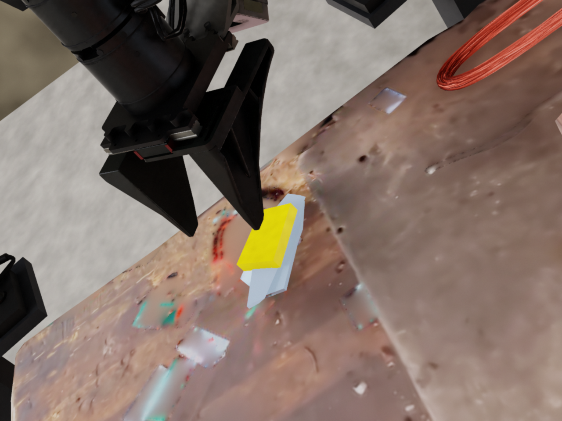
Judge whether the small yellow block seen at (271, 237) lies more than 80 centimeters away from the camera.
no
Looking at this photo, what's the depth of the pale angular scraps seen at (253, 277)?
60.0 centimeters
Give me the depth of the point at (260, 73).
54.5 centimeters
what depth is the point at (186, 68) at
51.8 centimeters
Please report the distance between the lens and the point at (31, 326).
74.9 centimeters
Report the point-to-point distance between the pale angular scraps seen at (253, 277) and the point at (31, 326).
26.0 centimeters
